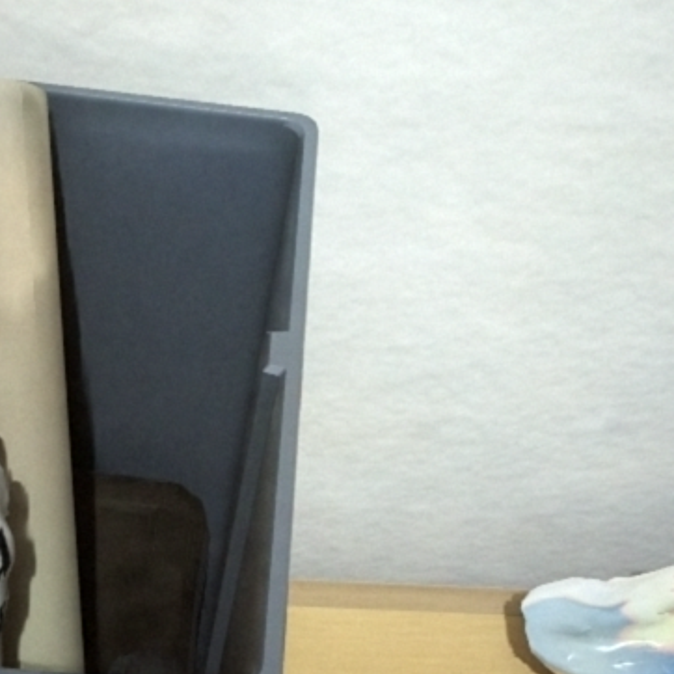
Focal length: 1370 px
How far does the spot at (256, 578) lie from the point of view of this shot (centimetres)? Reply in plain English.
The camera is separated from the spot at (256, 578) by 36.6 cm.
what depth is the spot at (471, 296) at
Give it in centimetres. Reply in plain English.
The z-distance from the camera to the spot at (471, 296) is 62.9 cm.
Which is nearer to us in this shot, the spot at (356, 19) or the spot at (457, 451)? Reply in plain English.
Looking at the spot at (356, 19) and the spot at (457, 451), what sits nearer the lens is the spot at (356, 19).
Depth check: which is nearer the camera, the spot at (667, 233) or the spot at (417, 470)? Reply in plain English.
Of the spot at (667, 233) and the spot at (417, 470), nearest the camera position is the spot at (667, 233).
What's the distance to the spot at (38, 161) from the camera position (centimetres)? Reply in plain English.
In camera coordinates, the spot at (38, 161) has a depth of 42.5 cm.
